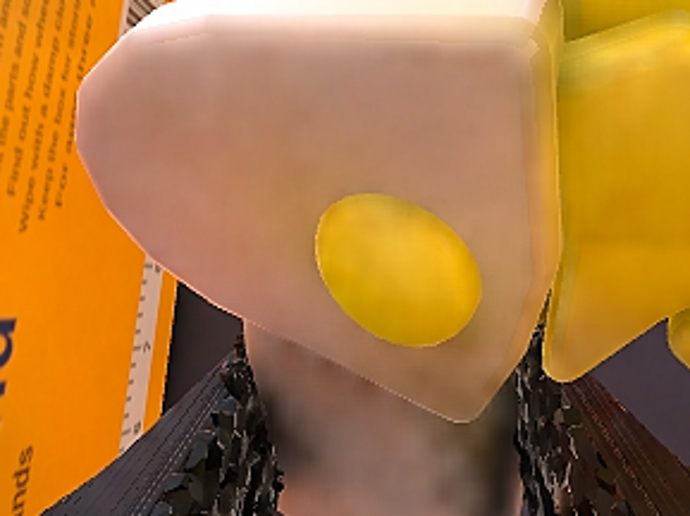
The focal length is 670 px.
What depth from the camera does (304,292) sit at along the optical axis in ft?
0.201

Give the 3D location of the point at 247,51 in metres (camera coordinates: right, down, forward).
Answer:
(-0.006, -0.014, 0.045)

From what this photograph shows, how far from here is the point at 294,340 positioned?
0.221 ft

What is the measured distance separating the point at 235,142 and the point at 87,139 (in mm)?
15

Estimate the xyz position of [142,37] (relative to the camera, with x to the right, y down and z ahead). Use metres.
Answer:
(-0.014, -0.016, 0.049)

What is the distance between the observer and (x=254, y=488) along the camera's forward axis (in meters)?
0.088

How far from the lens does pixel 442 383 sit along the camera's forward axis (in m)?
0.062

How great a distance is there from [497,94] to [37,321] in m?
0.184

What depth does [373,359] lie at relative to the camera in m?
0.064

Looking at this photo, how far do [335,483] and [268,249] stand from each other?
0.048 m

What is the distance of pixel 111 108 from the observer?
0.178ft

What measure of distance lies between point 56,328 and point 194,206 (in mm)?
163

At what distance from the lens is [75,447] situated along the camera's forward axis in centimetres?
22.2

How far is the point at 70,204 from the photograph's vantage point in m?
0.203

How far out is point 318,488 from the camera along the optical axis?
98 millimetres

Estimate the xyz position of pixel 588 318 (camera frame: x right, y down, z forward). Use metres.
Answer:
(0.019, 0.005, 0.051)
